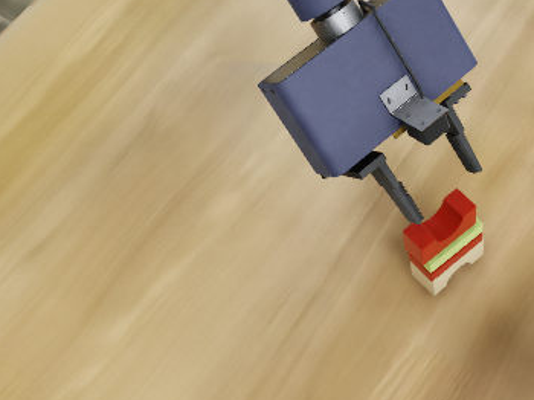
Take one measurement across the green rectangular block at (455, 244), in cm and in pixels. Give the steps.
Actual span: about 6.2 cm
Edges: (428, 270), (481, 221)
Span in the image = sqrt((481 - 428)^2 + (270 - 221)^2) = 72 px
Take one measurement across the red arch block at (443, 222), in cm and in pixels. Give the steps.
Actual span: about 6.6 cm
Edges: (408, 251), (471, 201)
Span in the image = sqrt((471 - 408)^2 + (251 - 201)^2) = 80 px
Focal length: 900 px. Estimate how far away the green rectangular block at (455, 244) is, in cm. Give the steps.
Distance from the camera = focal length * actual span / span in the image = 900 * 6.2 / 72 = 77.5 cm
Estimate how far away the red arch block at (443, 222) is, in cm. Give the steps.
Distance from the camera = focal length * actual span / span in the image = 900 * 6.6 / 80 = 74.2 cm
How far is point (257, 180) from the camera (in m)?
0.887
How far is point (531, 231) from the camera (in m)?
0.814
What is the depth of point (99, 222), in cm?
88.8
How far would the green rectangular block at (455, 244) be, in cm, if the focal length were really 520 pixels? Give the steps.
Distance from the camera = focal length * actual span / span in the image = 520 * 6.2 / 72 = 44.8 cm
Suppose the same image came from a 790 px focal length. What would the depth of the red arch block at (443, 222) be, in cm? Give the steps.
Distance from the camera = focal length * actual span / span in the image = 790 * 6.6 / 80 = 65.2 cm
